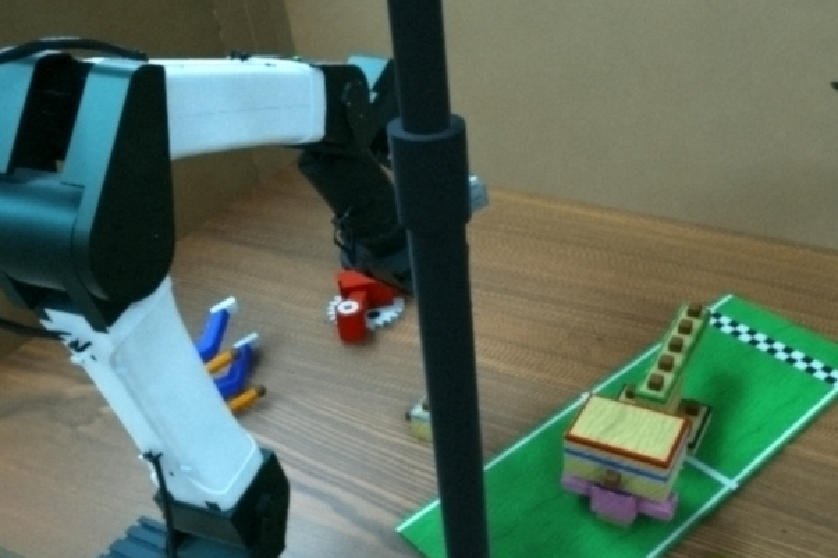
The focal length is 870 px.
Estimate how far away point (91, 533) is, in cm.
82.4
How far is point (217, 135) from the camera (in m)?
0.542
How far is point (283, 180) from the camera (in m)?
1.385
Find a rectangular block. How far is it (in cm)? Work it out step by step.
Pixel: (607, 420)
Opposite edges: (575, 418), (680, 449)
Size in the image = sqrt((680 - 575)**2 + (449 - 418)**2) = 109 px
True size ~ 9.7 cm
Depth = focal length * true size / size in the image = 870 * 9.7 / 109 = 77.4 cm
